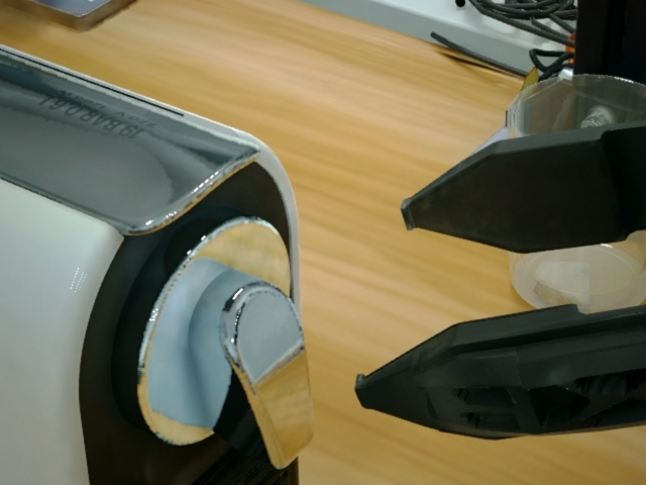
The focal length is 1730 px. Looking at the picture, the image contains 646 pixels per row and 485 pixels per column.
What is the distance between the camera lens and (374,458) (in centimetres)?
67.4

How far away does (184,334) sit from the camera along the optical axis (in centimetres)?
45.2

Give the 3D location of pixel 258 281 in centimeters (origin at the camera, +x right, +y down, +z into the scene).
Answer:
(-1.7, 1.0, 45.6)

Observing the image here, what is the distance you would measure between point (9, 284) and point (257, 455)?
84mm

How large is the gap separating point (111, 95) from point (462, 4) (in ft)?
1.75

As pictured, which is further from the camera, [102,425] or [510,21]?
[510,21]

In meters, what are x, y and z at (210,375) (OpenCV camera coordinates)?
(-0.030, 0.035, 0.458)

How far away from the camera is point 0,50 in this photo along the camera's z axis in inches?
19.90

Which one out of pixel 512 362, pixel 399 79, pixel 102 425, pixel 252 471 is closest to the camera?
pixel 512 362

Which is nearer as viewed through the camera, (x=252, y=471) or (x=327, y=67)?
(x=252, y=471)

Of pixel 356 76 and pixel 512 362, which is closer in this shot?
pixel 512 362

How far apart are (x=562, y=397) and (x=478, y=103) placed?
0.55 metres

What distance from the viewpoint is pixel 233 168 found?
1.425ft

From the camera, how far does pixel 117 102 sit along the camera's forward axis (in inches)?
18.45

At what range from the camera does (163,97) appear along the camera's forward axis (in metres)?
0.91

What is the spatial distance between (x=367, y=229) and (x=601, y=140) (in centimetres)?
40.6

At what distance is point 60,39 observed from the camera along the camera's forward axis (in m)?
0.96

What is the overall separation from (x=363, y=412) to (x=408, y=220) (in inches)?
11.14

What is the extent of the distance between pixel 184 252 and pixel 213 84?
48.0 cm

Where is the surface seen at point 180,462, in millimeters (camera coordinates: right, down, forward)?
(-41, 63, 492)

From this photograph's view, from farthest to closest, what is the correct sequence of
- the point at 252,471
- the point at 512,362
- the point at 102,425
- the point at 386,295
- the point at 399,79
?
the point at 399,79, the point at 386,295, the point at 252,471, the point at 102,425, the point at 512,362

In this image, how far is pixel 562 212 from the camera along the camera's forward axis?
412mm

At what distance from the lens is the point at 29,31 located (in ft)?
3.18
